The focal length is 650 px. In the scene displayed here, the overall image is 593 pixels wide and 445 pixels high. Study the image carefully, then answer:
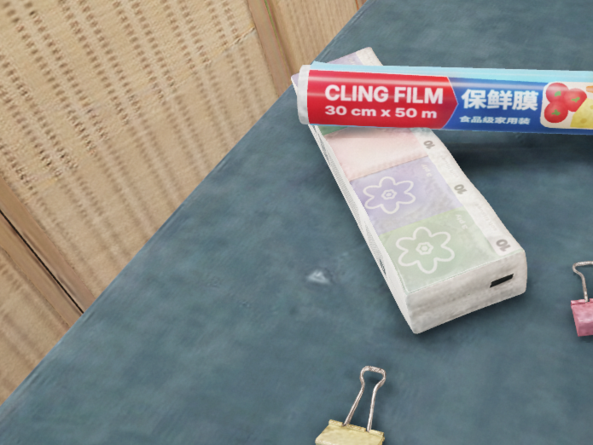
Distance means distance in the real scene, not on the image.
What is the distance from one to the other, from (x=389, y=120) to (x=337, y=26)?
972mm

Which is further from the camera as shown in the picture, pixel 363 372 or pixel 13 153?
pixel 13 153

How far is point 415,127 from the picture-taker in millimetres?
467

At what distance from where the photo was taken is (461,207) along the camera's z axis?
399 millimetres

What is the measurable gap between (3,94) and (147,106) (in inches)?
7.73

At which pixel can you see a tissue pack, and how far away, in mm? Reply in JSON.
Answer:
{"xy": [424, 215], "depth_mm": 401}

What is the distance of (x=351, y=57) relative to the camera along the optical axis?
556 mm

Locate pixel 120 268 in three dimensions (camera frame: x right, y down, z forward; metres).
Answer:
(-0.293, 0.076, 1.128)

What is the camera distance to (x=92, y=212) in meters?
1.05

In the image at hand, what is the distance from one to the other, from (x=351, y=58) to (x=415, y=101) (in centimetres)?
12.5

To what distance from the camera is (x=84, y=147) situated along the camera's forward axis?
3.241 feet

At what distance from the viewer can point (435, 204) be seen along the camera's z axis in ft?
1.33

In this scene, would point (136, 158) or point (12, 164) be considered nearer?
point (12, 164)

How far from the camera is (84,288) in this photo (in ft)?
3.62

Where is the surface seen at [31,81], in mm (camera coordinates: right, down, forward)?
(-353, -189, 901)

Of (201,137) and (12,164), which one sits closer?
(12,164)

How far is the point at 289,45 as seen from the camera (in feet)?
3.67

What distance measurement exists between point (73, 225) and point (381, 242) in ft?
2.49
